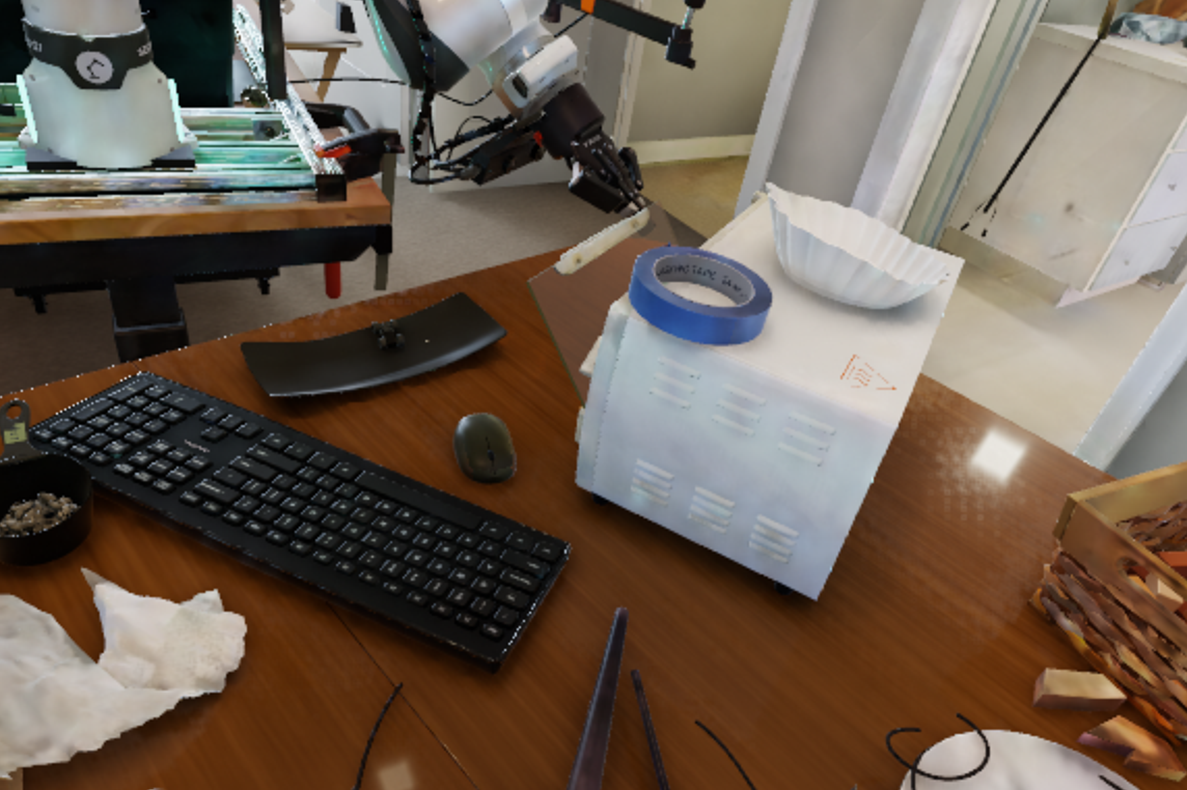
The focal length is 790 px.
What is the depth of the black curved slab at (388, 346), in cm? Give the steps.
Actual size ≈ 26.0 cm
Opposite edges: (255, 377), (497, 321)
Apparent size = √((497 − 255)² + (377 − 321)²) = 248 px
Depth = focal length × actual size / apparent size = 790 × 26.0 / 248 = 82.8 cm
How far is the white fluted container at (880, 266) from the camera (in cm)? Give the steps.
Actual size ≈ 13.9 cm
Opposite edges: (774, 230), (939, 286)
Apparent size = √((939 − 774)² + (286 − 230)²) = 174 px
Depth = focal length × actual size / apparent size = 790 × 13.9 / 174 = 63.1 cm
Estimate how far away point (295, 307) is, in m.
2.30
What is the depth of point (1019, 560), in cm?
74.7
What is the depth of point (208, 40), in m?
1.07
